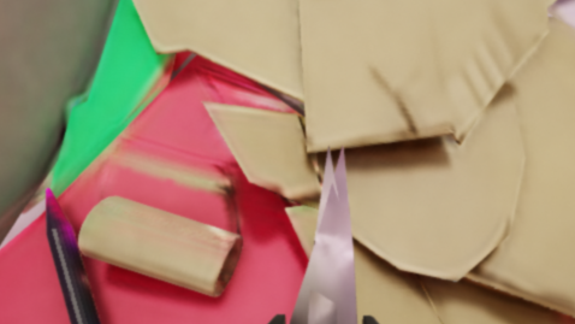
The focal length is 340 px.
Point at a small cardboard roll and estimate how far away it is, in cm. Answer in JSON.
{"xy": [122, 239], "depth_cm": 16.0}
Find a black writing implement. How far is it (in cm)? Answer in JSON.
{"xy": [64, 245], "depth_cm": 16.7}
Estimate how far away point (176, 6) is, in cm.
22.5
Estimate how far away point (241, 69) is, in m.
0.218
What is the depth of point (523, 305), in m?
0.210
